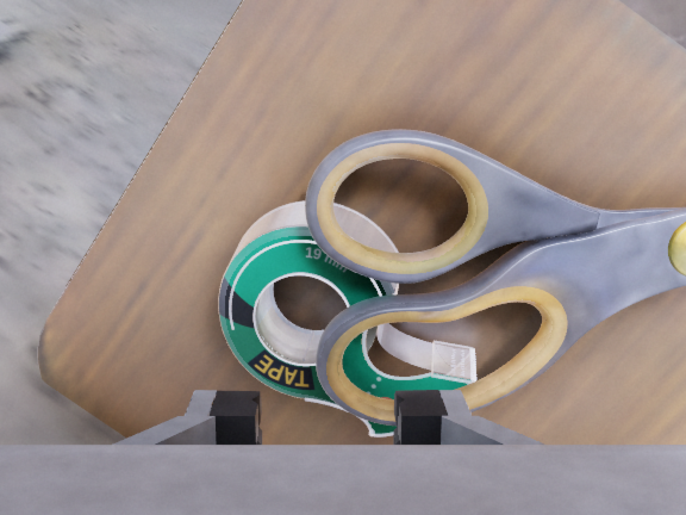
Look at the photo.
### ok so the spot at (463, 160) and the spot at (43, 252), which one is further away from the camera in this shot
spot at (43, 252)

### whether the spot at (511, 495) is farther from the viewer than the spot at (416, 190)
No

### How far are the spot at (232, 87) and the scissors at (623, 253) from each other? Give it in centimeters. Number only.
12.2

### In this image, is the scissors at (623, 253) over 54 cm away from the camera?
No

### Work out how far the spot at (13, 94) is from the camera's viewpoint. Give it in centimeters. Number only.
46.0

